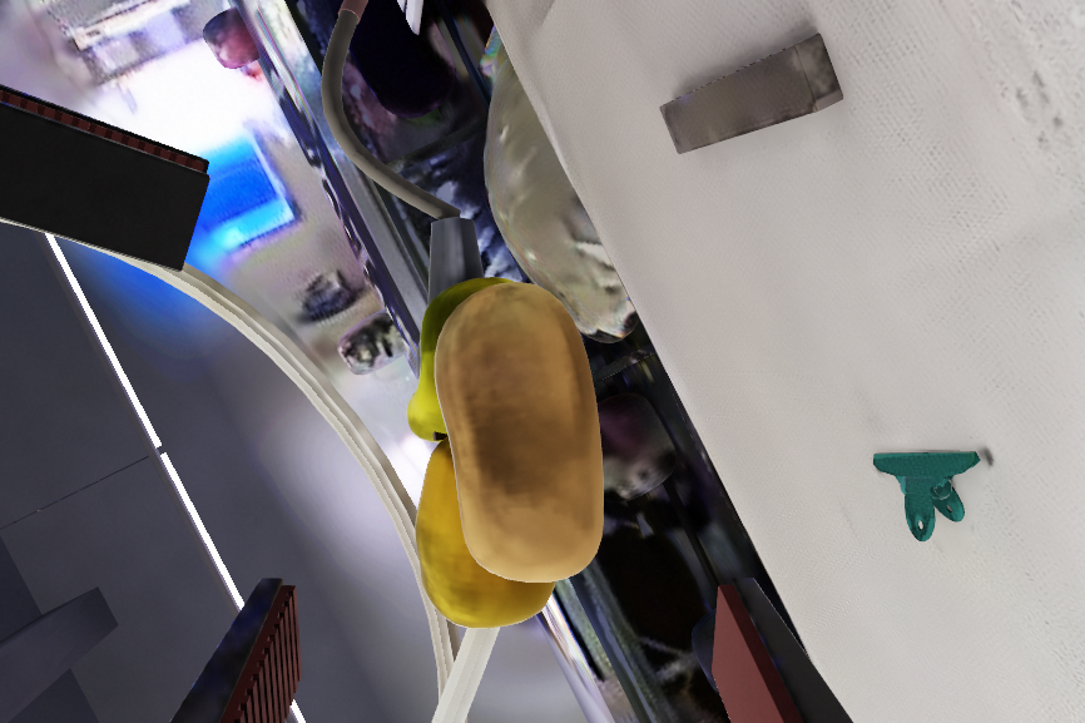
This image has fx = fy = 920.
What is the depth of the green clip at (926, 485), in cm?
71.9
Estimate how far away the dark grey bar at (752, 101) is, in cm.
68.6
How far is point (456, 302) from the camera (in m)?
0.254
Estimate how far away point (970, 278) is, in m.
0.590
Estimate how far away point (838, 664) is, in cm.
114.7
